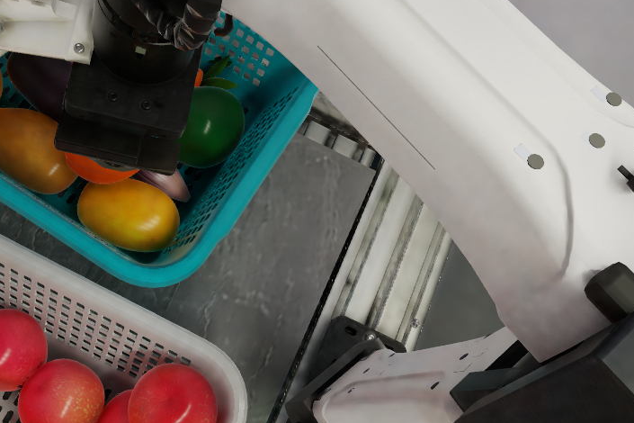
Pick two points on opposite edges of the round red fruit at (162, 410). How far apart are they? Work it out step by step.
Real size ≈ 6.0 cm
Endpoints: (127, 410), (217, 410)
Size in pixels = 217 - 127 = 90 px
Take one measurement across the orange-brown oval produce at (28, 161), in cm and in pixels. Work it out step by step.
Real size ≈ 7.6 cm
Endpoints: (8, 108), (41, 193)
Size in pixels = √((41 - 8)² + (193 - 108)²) = 91 px
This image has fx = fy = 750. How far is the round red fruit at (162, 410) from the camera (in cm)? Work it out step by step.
Depth = focal length · real size / size in pixels = 750 · 6.0 / 90 = 50.0 cm
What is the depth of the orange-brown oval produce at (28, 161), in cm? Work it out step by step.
Depth = focal length · real size / size in pixels = 750 · 7.6 / 91 = 62.6 cm
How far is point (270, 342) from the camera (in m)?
0.637
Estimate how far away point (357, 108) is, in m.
0.241
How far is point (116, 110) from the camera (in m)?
0.399
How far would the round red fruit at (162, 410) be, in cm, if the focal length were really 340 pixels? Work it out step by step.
Depth = focal length · real size / size in pixels = 340 · 6.0 / 90 = 22.7 cm
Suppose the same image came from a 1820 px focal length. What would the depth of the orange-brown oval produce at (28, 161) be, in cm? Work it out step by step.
Depth = focal length · real size / size in pixels = 1820 · 7.6 / 91 = 152.0 cm
